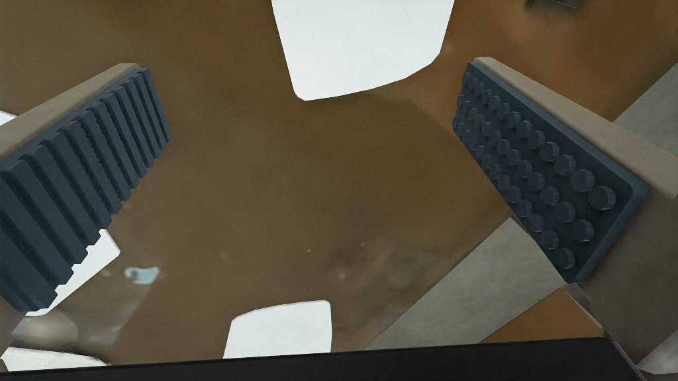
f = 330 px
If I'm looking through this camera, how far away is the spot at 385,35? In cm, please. The range from the camera to the spot at 385,35 is 11.3 cm.
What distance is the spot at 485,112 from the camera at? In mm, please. In camera coordinates, the spot at 485,112 has a depth of 74 mm.
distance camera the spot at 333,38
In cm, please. Seen from the camera, the spot at 333,38 lies at a depth of 11.1 cm.
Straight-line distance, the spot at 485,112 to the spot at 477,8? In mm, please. The direct distance between the spot at 485,112 and the spot at 477,8 works out to 64 mm.
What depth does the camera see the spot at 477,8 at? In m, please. Relative to the camera, the spot at 477,8 sits at a depth of 0.115 m.
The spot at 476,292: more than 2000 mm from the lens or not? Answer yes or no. No.
